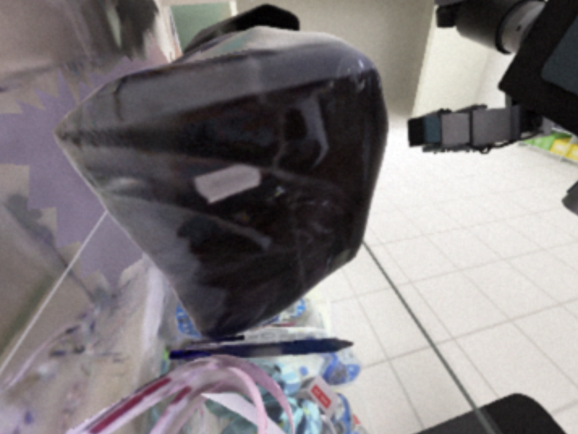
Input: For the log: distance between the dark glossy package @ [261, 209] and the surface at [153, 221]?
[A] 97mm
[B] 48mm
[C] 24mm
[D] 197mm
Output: [B]
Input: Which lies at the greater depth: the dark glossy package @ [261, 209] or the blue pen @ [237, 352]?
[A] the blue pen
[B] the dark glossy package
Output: [A]
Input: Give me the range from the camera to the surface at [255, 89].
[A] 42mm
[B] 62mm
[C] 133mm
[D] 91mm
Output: [D]
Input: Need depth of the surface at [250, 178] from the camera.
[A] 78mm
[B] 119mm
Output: [B]
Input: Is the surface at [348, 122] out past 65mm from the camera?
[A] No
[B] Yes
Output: [B]
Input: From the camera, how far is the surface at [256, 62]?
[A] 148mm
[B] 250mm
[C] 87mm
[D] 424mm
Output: [C]
